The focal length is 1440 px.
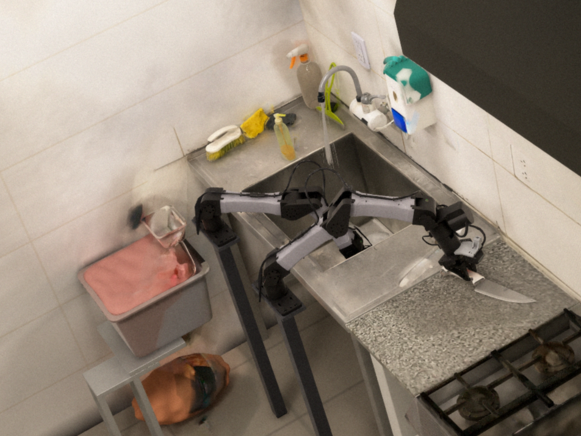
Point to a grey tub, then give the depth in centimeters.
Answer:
(172, 303), 484.3 centimeters

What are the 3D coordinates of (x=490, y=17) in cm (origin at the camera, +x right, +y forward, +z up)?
(40.2, 288.0, 40.2)

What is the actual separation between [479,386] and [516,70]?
129.0cm

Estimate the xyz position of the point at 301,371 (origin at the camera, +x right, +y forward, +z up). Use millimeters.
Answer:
(33, 4484, -479)

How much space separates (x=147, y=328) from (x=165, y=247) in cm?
29.3

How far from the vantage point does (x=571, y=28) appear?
2.674 metres

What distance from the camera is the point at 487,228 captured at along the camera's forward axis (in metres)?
4.341

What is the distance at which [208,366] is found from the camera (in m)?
5.254

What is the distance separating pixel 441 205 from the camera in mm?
4106

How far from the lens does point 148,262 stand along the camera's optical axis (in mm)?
4950

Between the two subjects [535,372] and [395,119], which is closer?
[535,372]

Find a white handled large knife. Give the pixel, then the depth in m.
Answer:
[495, 292], 4.110 m

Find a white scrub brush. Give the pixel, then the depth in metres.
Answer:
(221, 148), 4.964 metres

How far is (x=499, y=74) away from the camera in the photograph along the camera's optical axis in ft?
9.404

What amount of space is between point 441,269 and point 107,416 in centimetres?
138.4

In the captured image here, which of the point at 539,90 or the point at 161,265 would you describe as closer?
the point at 539,90

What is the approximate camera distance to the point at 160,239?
16.110ft

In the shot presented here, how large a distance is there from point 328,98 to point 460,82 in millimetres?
1925

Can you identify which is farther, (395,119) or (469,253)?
(395,119)

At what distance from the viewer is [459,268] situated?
13.496ft
